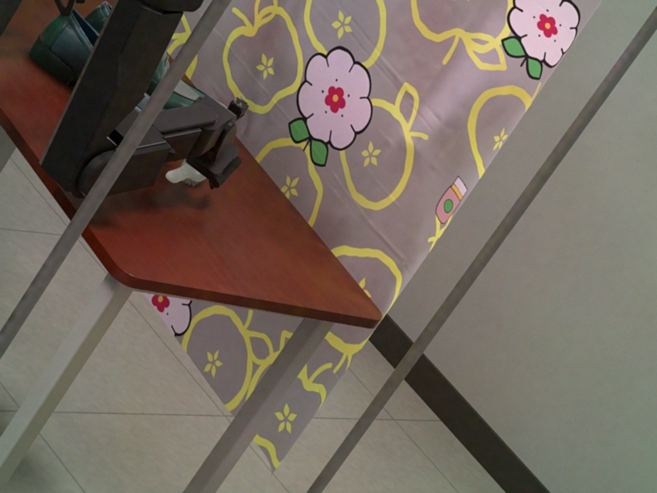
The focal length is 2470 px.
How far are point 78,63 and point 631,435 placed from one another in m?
1.916

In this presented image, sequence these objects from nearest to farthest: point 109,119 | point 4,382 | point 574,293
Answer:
point 109,119 → point 4,382 → point 574,293

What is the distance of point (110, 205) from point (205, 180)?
33.8 cm

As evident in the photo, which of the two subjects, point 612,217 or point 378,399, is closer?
point 378,399

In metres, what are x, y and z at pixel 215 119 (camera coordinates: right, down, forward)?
(-0.179, -0.200, 3.893)

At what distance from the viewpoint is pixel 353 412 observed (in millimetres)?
5602

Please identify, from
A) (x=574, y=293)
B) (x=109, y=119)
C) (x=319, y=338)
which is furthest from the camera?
(x=574, y=293)

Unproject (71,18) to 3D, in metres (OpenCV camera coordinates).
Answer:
(-0.430, -0.382, 4.133)

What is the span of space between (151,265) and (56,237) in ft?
5.705

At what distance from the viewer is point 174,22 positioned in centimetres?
359.2

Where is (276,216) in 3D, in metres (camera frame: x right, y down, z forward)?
(-0.088, -0.052, 4.216)

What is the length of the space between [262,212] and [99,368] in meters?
1.004

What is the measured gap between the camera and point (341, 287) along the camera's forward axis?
4.117 meters

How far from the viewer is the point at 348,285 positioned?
414.1 centimetres

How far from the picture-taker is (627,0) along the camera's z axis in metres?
5.614

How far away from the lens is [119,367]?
5.132 m

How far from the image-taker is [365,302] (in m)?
4.124

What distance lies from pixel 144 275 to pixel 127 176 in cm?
15.1

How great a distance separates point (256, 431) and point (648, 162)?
1.661 meters

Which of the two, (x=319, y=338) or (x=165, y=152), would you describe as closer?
(x=165, y=152)

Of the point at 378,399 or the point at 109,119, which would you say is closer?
the point at 109,119

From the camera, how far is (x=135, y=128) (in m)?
3.366

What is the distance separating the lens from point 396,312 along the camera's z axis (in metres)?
5.956
